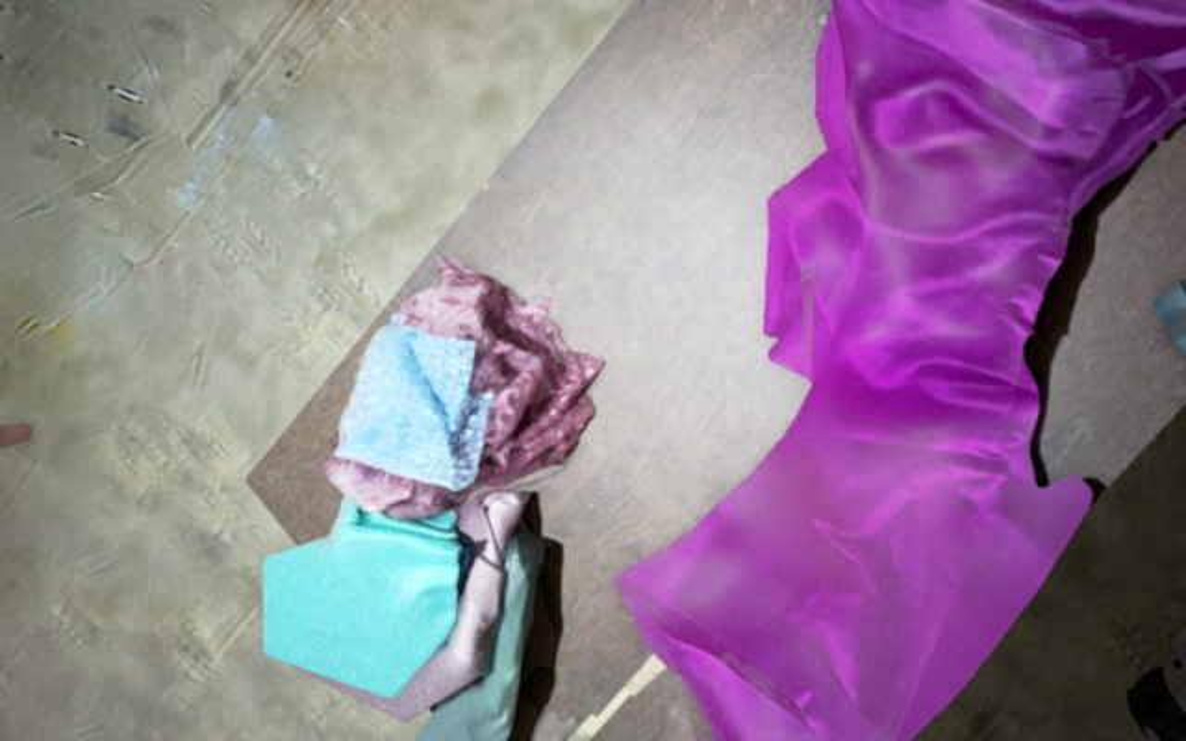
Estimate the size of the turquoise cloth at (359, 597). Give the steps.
Real size ≈ 22.7 cm
Opposite edges: (346, 683), (373, 511)
Size in pixels = √((373 − 346)² + (683 − 511)²) = 174 px
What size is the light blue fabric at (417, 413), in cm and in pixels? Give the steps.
Real size ≈ 18.2 cm
Opposite edges: (402, 475), (437, 335)
Size in pixels = √((437 − 402)² + (475 − 335)²) = 144 px
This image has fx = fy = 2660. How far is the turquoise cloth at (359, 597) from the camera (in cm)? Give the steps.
Depth = focal length × real size ÷ size in pixels = 2660 × 22.7 ÷ 174 = 347.0 cm
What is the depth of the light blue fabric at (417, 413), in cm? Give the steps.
Depth = focal length × real size ÷ size in pixels = 2660 × 18.2 ÷ 144 = 336.2 cm
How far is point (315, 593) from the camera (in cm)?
339.4
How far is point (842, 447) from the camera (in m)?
3.273
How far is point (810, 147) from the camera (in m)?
3.296
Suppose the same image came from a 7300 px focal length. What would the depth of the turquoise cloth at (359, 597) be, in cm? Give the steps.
Depth = focal length × real size ÷ size in pixels = 7300 × 22.7 ÷ 174 = 952.4 cm
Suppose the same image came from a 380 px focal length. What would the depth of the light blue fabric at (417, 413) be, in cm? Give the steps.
Depth = focal length × real size ÷ size in pixels = 380 × 18.2 ÷ 144 = 48.0 cm
